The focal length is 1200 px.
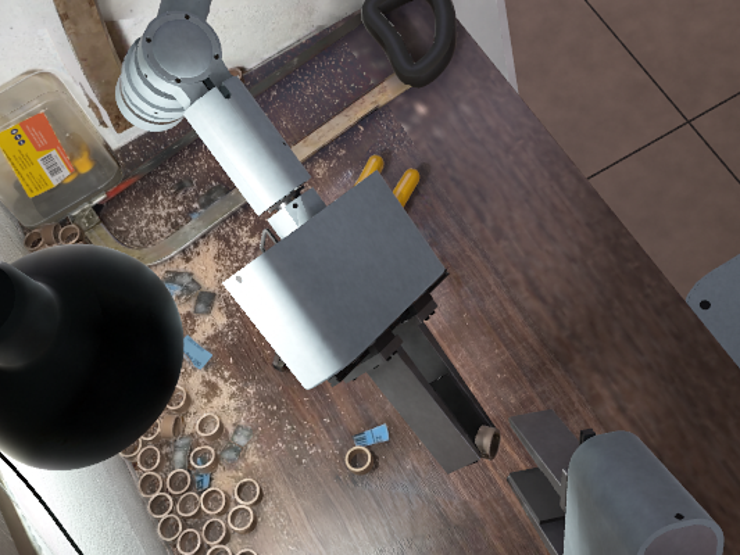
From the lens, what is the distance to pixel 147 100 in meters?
0.774

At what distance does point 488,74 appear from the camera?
108.6 cm

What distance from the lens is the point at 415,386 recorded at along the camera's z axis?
0.752 metres

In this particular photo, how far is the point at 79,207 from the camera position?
1088mm

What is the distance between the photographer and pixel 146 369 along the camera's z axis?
2.076 feet

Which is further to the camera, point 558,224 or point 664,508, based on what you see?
point 558,224

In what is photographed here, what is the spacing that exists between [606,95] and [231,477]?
117.9cm

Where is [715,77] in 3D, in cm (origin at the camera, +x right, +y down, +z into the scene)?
(55.3, -32.1, 190.2)

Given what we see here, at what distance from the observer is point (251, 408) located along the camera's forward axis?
982 millimetres

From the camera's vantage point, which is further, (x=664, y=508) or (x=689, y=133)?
(x=689, y=133)

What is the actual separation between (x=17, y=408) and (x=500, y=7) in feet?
2.801

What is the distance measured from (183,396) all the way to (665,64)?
4.012ft

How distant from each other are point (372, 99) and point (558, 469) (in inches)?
19.30

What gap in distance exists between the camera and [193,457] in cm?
96.1

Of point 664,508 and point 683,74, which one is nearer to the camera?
point 664,508

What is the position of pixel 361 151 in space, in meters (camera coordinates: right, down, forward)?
(-0.007, -0.113, 1.075)

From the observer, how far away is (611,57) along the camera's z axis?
1958 millimetres
